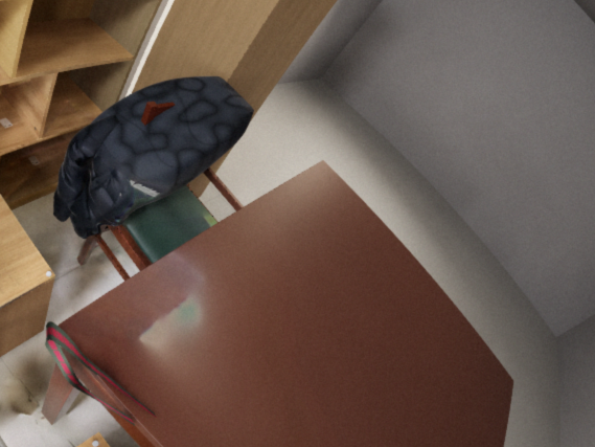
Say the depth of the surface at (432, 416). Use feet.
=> The range from the camera to the surface at (432, 416) is 4.4 feet.
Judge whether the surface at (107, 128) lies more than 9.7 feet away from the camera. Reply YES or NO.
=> NO
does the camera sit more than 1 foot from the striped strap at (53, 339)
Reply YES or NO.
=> YES
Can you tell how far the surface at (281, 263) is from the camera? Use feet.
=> The distance from the camera to the surface at (281, 263) is 4.5 feet.
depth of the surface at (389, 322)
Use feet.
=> The camera is separated from the surface at (389, 322) by 5.0 feet.
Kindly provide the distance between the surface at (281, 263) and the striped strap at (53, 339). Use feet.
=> The striped strap at (53, 339) lies at a distance from the surface at (281, 263) of about 2.5 feet.
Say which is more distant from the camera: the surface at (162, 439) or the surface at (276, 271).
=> Of the surface at (162, 439) and the surface at (276, 271), the one farther from the camera is the surface at (276, 271).
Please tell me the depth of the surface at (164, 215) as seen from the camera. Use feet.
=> The z-distance from the camera to the surface at (164, 215) is 5.2 feet.
